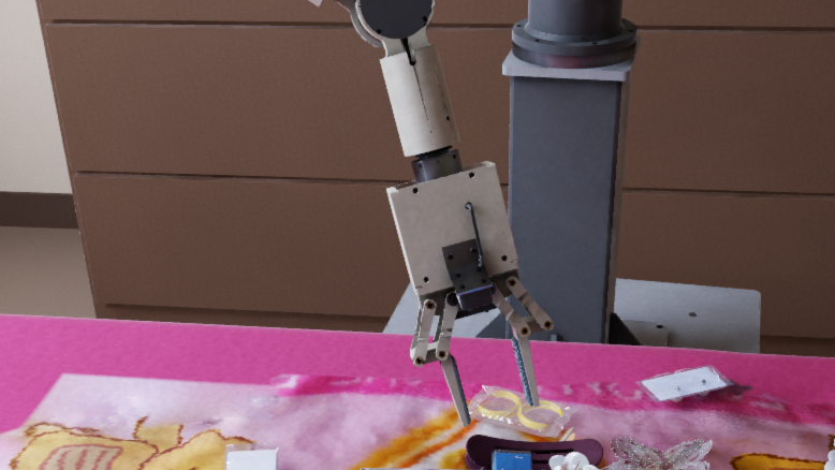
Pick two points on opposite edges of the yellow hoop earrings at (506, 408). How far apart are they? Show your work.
True size ≈ 9.0 cm
Opposite edges: (471, 399), (565, 423)
Size in pixels = √((565 − 471)² + (423 − 399)²) = 97 px
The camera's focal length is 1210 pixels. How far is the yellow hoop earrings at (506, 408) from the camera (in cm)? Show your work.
Distance from the camera = focal length × true size / size in pixels = 1210 × 9.0 / 97 = 112.3 cm
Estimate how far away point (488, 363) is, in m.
1.16
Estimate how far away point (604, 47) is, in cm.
126.8
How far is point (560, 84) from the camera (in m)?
1.29
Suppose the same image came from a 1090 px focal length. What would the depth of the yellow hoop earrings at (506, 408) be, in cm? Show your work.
Distance from the camera = focal length × true size / size in pixels = 1090 × 9.0 / 97 = 101.1 cm
